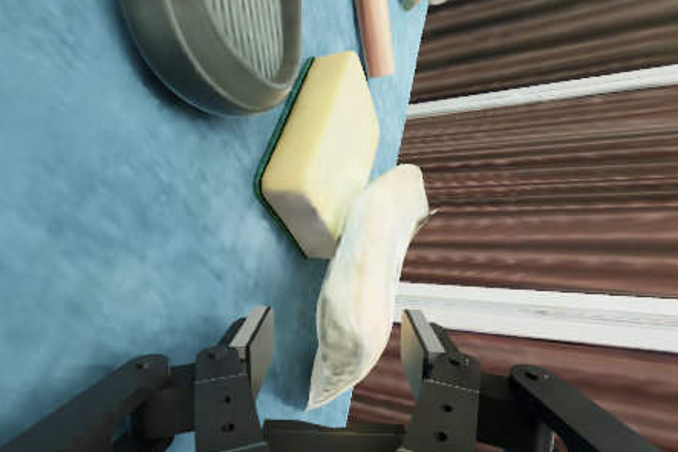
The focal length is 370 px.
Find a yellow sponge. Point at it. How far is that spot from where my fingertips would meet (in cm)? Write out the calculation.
Where the fingertips would meet: at (336, 334), depth ≈ 14.9 cm
Yellow sponge: at (322, 152), depth ≈ 18.2 cm
Ahead = object depth − fingertip depth = 18.2 − 14.9 = 3.3 cm
Right of the fingertips ≈ -0.6 cm
Down from the fingertips ≈ -7.9 cm
Straight-line distance = √(ahead² + right² + down²) = √(3.3² + (-0.6)² + (-7.9)²) = 8.6 cm
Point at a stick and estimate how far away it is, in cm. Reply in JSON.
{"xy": [369, 0], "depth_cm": 29.3}
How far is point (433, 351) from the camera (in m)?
0.112
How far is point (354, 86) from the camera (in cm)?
22.0
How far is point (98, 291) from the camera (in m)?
0.111
